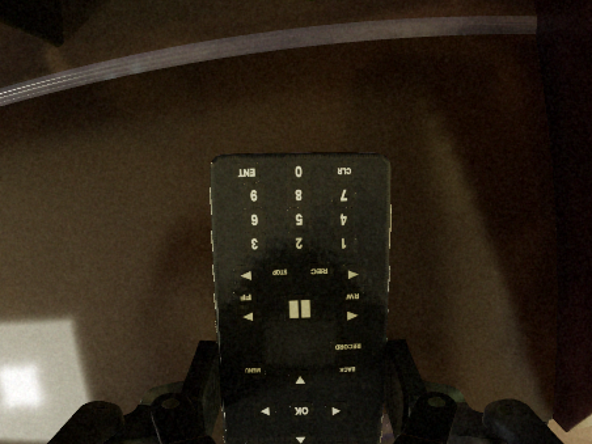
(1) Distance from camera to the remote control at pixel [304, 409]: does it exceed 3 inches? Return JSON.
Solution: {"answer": true}
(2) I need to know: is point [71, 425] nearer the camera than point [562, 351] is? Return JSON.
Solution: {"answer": true}
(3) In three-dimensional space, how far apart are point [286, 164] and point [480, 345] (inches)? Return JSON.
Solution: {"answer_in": 6.5}
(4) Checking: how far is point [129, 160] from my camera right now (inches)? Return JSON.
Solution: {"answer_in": 9.6}
